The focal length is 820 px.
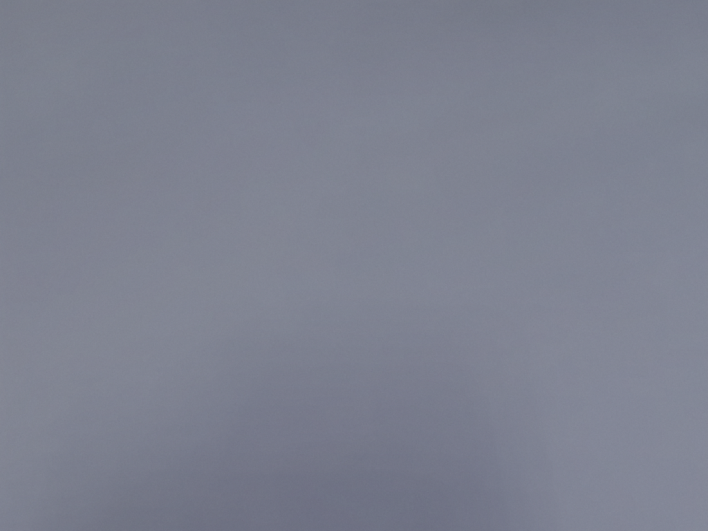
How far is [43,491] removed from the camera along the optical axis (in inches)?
4.22

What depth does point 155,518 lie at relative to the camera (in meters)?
0.105

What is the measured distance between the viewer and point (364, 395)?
0.114 meters

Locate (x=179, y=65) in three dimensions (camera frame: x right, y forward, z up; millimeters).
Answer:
(-32, 151, 37)

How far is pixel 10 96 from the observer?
14.7 centimetres

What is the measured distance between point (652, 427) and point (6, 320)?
9.4cm

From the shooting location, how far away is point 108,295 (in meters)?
0.124

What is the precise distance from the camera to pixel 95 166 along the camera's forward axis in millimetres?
138

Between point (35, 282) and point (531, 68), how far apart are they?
93 mm

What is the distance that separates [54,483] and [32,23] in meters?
0.094

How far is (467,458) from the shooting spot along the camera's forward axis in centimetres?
10.8

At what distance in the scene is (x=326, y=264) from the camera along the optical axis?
0.126 m

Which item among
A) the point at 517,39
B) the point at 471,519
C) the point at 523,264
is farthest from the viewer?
the point at 517,39

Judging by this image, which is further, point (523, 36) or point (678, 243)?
point (523, 36)

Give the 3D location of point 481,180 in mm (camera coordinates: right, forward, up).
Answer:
(21, 135, 14)

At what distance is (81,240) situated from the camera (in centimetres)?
12.9

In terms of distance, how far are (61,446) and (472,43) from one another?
0.100 m

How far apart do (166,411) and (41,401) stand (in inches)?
0.70

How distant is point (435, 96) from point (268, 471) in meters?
0.073

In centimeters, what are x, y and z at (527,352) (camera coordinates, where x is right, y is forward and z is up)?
(2.5, 11.7, -1.2)

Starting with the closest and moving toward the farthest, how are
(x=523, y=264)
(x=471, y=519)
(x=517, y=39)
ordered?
(x=471, y=519) < (x=523, y=264) < (x=517, y=39)

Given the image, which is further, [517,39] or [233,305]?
[517,39]

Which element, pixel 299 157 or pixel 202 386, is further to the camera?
pixel 299 157
